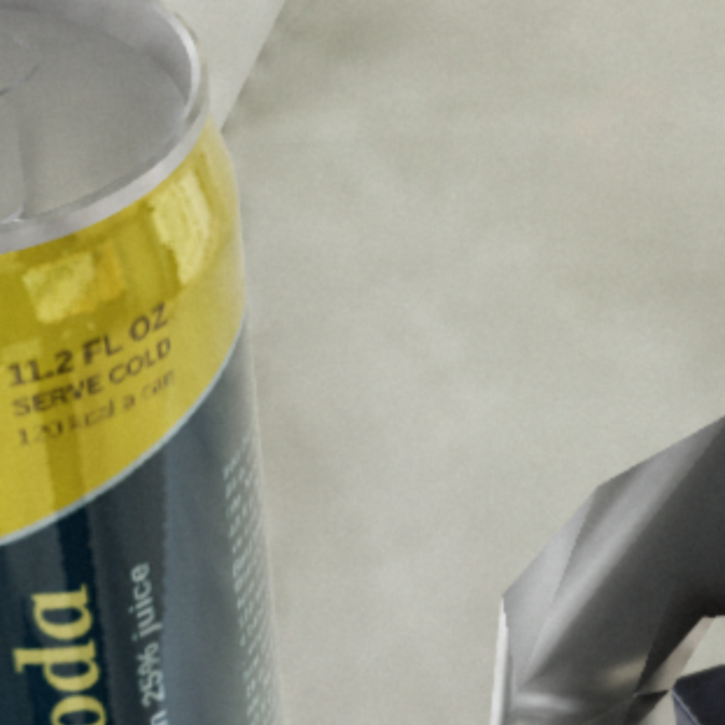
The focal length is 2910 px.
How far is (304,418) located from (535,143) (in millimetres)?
89

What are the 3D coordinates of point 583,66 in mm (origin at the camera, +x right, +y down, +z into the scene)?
(43, -57, 563)

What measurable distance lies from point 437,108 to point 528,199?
1.37 inches

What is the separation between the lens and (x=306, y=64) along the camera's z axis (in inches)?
22.36

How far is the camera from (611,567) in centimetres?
10.6

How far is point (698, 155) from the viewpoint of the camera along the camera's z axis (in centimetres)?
53.7

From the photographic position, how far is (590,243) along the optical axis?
1.695ft

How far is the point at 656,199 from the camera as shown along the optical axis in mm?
526

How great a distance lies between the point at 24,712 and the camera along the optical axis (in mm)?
305

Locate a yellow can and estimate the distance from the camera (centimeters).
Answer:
(57, 581), 29.5 centimeters

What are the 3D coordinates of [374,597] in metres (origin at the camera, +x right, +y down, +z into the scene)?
(0.002, 0.036, 0.446)

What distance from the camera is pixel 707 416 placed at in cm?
47.7

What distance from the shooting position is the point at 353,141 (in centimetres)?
54.6
